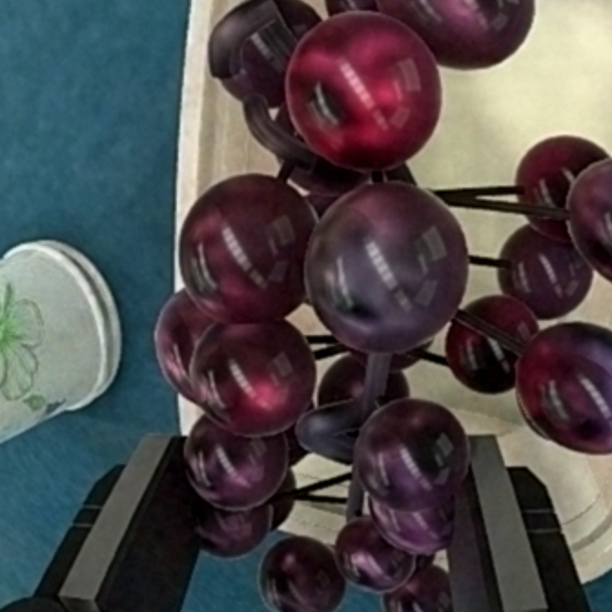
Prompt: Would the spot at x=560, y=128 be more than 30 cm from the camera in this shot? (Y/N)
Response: N

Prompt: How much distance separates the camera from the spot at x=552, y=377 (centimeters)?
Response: 6.4 cm

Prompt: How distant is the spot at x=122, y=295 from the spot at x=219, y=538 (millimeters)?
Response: 145 mm

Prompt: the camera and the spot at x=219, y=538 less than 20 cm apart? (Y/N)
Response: Y

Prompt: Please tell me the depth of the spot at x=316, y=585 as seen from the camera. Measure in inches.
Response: 3.7 in

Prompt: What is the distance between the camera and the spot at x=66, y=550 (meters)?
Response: 0.068 m

